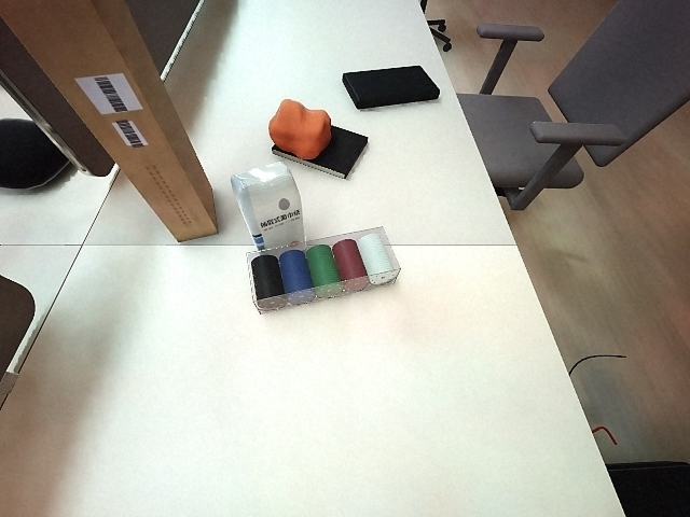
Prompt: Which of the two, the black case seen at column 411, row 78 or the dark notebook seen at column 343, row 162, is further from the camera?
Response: black case

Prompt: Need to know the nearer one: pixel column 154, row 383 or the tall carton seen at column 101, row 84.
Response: tall carton seen at column 101, row 84

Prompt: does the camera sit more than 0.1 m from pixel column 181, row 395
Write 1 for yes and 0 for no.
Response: 1

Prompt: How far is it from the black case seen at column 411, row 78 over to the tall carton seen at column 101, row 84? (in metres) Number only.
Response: 0.649

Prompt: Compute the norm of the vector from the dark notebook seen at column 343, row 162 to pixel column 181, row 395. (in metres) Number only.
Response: 0.450

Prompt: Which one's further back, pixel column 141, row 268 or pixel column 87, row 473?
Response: pixel column 141, row 268

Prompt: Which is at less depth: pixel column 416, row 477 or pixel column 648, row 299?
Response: pixel column 416, row 477

